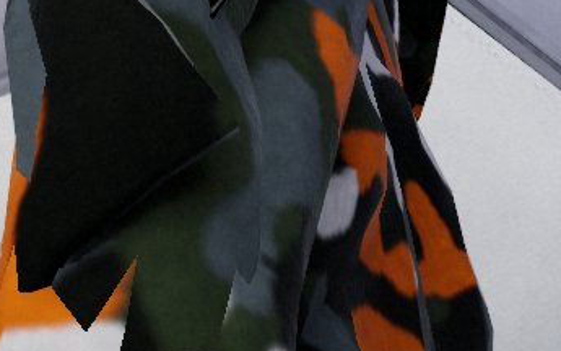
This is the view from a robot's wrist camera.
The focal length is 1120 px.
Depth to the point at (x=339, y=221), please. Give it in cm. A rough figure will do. 12 cm
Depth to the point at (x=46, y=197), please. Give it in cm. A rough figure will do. 8 cm
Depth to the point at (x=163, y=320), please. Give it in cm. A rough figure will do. 8 cm
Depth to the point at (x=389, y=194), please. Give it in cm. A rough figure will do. 15 cm
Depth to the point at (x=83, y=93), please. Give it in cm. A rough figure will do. 8 cm
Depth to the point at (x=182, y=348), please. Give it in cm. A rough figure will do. 8 cm
